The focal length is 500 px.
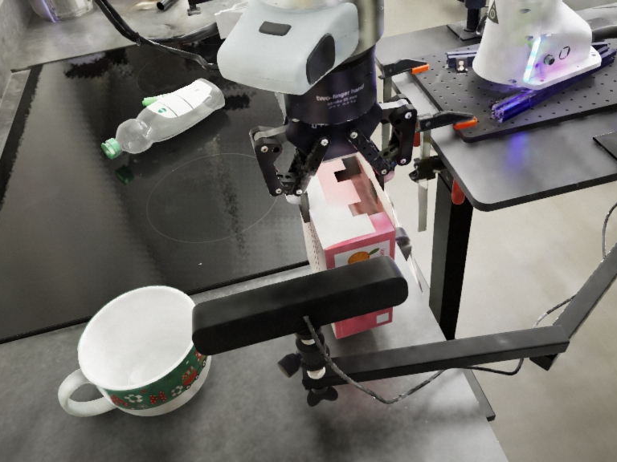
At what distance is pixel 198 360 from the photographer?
0.507 metres

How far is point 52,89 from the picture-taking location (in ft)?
3.559

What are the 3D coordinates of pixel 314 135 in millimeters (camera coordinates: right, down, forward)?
(5, -80, 417)

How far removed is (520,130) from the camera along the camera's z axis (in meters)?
0.859

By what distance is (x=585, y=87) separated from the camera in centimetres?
90.8

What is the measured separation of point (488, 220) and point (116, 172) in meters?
1.487

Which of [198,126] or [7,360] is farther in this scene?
[198,126]

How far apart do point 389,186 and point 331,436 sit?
1714 millimetres

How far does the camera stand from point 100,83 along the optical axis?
1.079 metres

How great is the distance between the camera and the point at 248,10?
0.336 metres

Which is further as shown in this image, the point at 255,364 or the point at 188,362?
the point at 255,364

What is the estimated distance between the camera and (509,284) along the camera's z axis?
1714 mm

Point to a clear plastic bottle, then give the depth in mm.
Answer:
(189, 111), 883 mm

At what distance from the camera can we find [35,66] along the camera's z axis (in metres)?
1.173

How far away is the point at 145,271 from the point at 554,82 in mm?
747

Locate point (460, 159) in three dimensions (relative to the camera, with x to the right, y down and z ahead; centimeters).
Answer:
(25.2, -11.9, 82.8)

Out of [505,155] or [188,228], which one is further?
[505,155]

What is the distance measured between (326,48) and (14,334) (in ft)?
1.797
